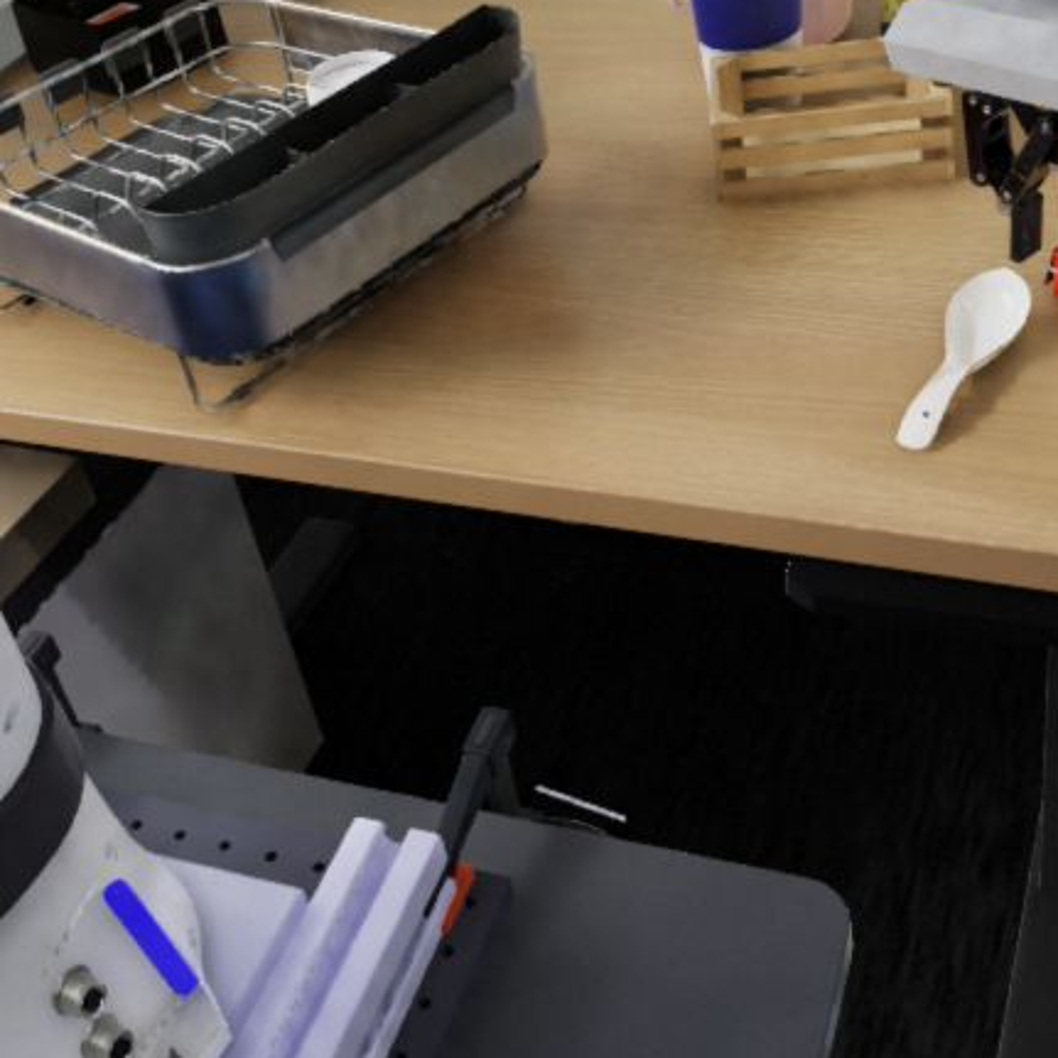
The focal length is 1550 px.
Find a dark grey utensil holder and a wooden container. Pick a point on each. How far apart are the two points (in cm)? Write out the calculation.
Dark grey utensil holder: at (467, 67), depth ≈ 96.9 cm
Wooden container: at (853, 153), depth ≈ 103.7 cm
Offset across the image ≈ 26.1 cm
Depth offset = 103.7 - 96.9 = 6.8 cm
Total distance = sqrt(offset across the image^2 + depth offset^2) = sqrt(26.1^2 + 6.8^2) = 27.0 cm
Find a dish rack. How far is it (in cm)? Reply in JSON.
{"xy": [94, 244], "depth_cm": 92.3}
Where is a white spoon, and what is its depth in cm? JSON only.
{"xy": [968, 325], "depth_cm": 89.1}
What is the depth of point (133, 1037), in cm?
57.6
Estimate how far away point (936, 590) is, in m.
0.78
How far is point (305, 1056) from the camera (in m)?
0.59
